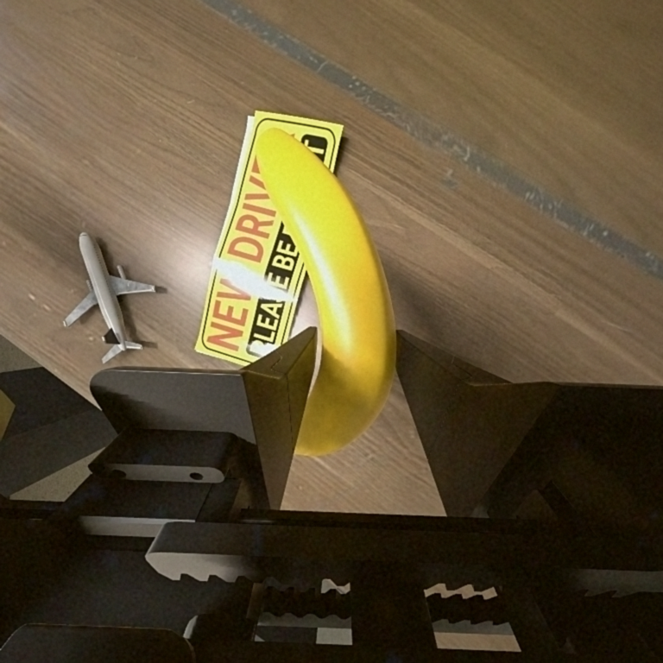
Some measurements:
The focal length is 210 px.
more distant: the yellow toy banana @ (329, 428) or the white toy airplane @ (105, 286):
the white toy airplane
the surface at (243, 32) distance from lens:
232 millimeters
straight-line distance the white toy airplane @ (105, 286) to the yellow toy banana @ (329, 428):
305 millimeters
